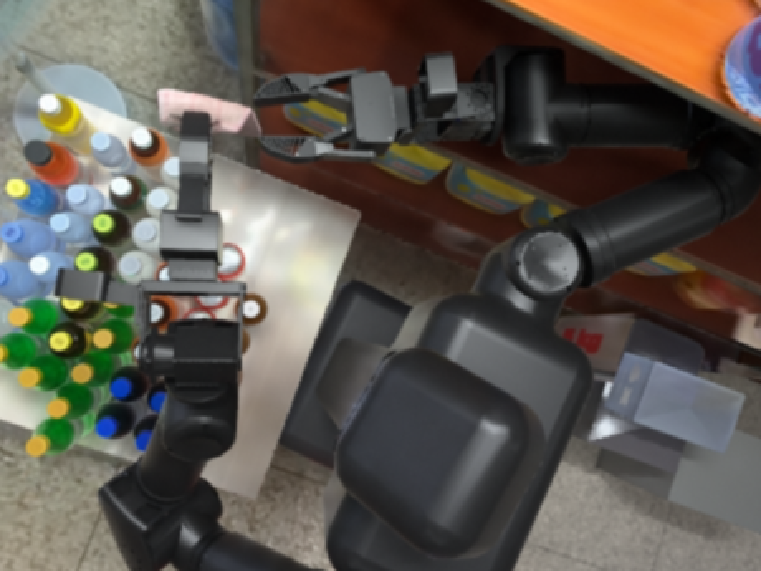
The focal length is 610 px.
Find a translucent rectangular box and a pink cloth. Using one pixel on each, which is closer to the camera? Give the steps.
Translucent rectangular box: at (679, 407), depth ≈ 141.6 cm
Pink cloth: at (172, 106), depth ≈ 61.8 cm
Comparison: 61.8 < 141.6
Closer: pink cloth
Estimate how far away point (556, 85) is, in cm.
69.9
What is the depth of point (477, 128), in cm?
70.4
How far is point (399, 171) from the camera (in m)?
1.248
